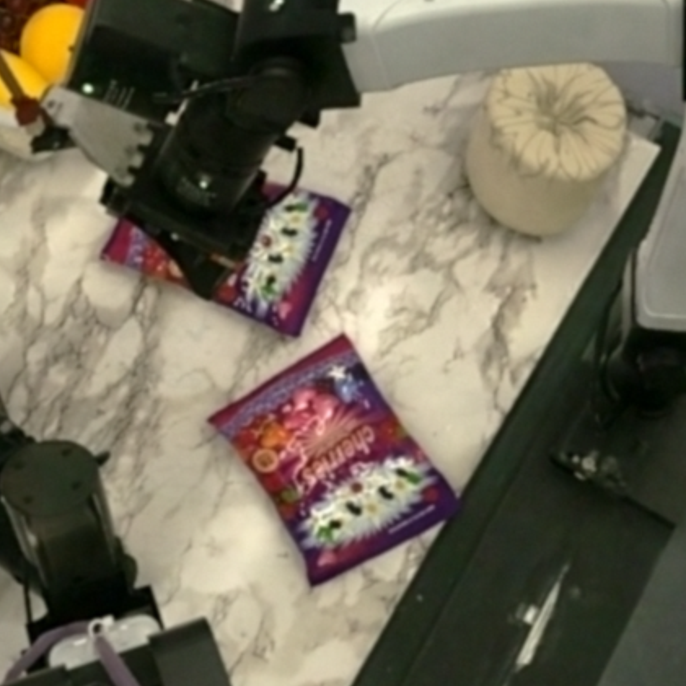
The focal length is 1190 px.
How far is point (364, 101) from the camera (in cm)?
107.4
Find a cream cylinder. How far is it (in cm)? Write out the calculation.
Pixel: (571, 116)
Edge pixels: (475, 118), (610, 169)
Apparent size = sqrt((610 - 475)**2 + (169 - 118)**2) = 144 px
Actual size ~ 12.0 cm
Depth = focal length * actual size / apparent size = 1190 * 12.0 / 144 = 99.2 cm
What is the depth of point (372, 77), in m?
0.63
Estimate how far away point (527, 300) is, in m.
1.02
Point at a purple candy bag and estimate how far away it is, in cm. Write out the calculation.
Pixel: (357, 483)
Edge pixels: (278, 373), (389, 550)
Apparent size = sqrt((389 - 278)**2 + (550 - 373)**2) = 209 px
Actual size ~ 16.6 cm
Depth = focal length * actual size / apparent size = 1190 * 16.6 / 209 = 94.5 cm
